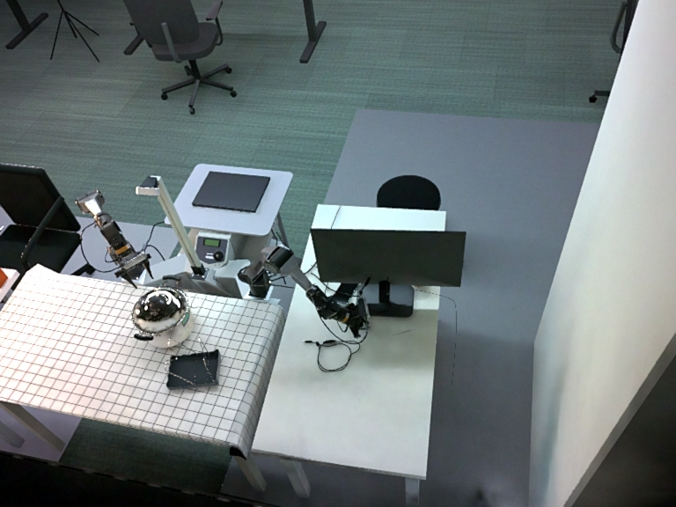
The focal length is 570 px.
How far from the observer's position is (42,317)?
8.035ft

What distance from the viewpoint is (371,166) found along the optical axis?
3.97 meters

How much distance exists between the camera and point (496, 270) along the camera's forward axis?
329.3cm

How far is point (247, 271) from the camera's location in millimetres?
2248

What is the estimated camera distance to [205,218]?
2648mm

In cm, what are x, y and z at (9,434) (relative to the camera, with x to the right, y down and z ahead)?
(-160.1, 88.1, 279.8)

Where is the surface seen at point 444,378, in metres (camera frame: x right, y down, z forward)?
(0.535, 0.628, 2.896)

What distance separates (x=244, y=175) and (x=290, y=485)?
4.814ft

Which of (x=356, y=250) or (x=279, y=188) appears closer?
(x=356, y=250)

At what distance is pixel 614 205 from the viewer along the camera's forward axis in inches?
62.21

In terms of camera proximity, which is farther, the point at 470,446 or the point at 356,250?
the point at 470,446

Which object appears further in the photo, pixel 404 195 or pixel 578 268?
pixel 404 195

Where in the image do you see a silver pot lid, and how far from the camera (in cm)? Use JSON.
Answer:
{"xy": [157, 315], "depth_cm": 219.0}

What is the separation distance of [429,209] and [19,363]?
200.3cm

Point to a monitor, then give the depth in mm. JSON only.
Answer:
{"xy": [424, 260], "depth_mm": 2095}

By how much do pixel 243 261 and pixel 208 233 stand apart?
0.20 metres

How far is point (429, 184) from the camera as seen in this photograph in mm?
3114

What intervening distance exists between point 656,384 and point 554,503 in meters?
1.03

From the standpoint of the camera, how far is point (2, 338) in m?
2.40

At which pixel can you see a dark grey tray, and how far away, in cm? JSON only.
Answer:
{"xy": [182, 371], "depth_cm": 220.8}
